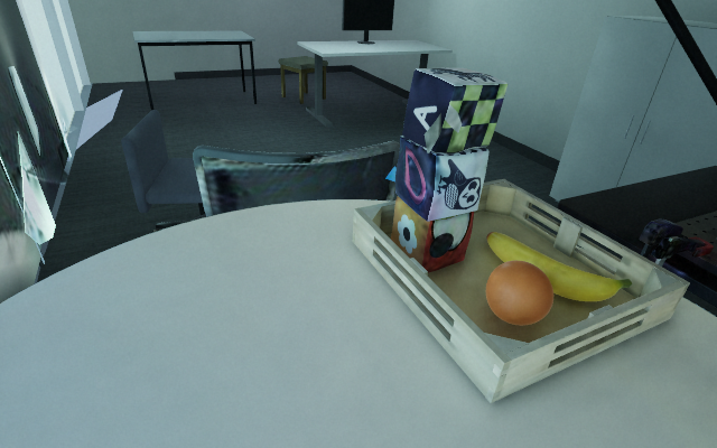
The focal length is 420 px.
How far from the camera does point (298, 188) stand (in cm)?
94.2

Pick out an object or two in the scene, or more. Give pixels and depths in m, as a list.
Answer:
- patterned soft toy block (446, 190): 0.496 m
- orange (532, 294): 0.438 m
- banana (575, 282): 0.502 m

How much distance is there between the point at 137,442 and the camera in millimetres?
347

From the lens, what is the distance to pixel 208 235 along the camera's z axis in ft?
2.024

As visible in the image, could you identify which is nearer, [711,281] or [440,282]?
[440,282]

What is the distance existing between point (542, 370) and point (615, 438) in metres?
0.077

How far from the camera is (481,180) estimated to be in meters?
0.517

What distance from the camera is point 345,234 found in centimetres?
63.7

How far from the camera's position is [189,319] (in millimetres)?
470

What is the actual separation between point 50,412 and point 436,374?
34.9cm

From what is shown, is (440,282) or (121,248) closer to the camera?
(440,282)

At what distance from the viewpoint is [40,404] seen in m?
0.372

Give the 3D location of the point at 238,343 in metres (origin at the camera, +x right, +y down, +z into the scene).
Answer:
(-0.127, 0.126, 0.444)

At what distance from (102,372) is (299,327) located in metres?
0.193

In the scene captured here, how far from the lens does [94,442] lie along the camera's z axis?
345 millimetres

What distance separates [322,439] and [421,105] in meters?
0.355

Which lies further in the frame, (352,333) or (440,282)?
(440,282)

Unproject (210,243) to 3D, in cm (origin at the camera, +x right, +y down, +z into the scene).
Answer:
(-21.1, 2.8, 60.0)
